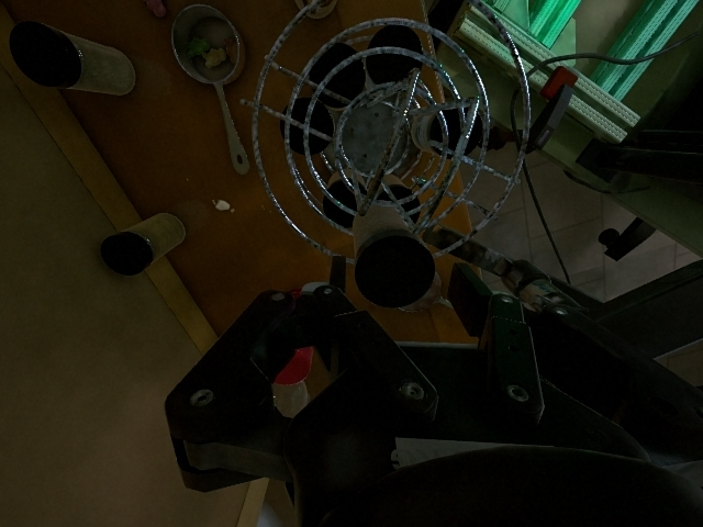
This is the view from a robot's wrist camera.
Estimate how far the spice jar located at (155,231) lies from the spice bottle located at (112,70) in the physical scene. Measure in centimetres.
Best guess: 16 centimeters.
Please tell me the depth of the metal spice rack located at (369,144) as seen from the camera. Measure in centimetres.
Depth: 36 centimeters.
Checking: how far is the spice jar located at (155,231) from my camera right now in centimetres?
Maybe 35 centimeters.
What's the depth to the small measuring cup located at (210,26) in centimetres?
32 centimeters.
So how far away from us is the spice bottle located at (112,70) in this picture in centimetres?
30 centimeters or so.
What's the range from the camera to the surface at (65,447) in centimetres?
25 centimeters or so.
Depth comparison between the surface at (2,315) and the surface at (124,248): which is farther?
Looks like the surface at (124,248).
